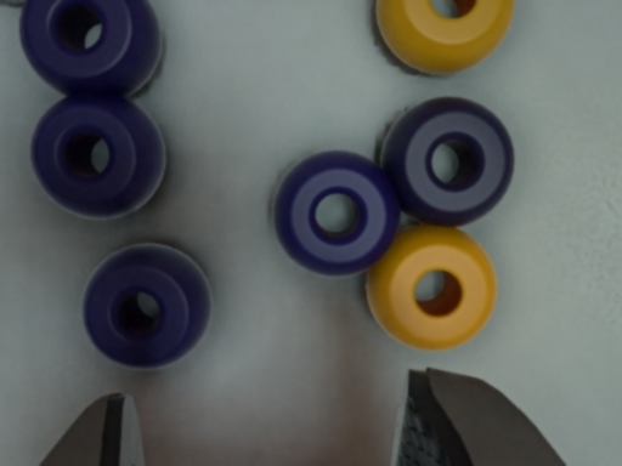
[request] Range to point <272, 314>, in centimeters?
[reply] 15.6 centimeters
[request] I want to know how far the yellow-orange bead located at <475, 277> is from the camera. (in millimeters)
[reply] 136 millimeters
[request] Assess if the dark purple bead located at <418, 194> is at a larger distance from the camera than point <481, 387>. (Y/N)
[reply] Y
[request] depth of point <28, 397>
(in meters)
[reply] 0.158 meters
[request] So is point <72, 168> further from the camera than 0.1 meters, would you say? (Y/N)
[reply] Y
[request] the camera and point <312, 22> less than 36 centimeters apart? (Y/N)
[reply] Y
